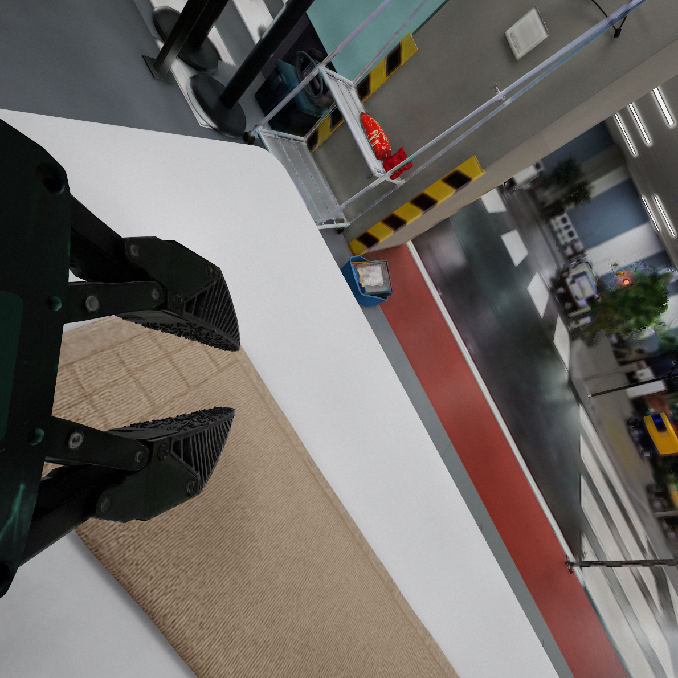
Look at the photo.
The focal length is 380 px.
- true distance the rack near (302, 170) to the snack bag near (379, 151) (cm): 45.3
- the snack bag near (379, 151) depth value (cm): 172.4
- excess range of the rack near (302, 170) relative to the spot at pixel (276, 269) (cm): 156.3
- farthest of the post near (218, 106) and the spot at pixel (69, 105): post near (218, 106)
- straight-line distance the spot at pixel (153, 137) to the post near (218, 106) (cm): 166.5
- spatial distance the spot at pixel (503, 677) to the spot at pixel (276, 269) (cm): 54.7
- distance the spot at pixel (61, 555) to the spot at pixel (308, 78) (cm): 190.1
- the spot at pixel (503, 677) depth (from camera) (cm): 44.2
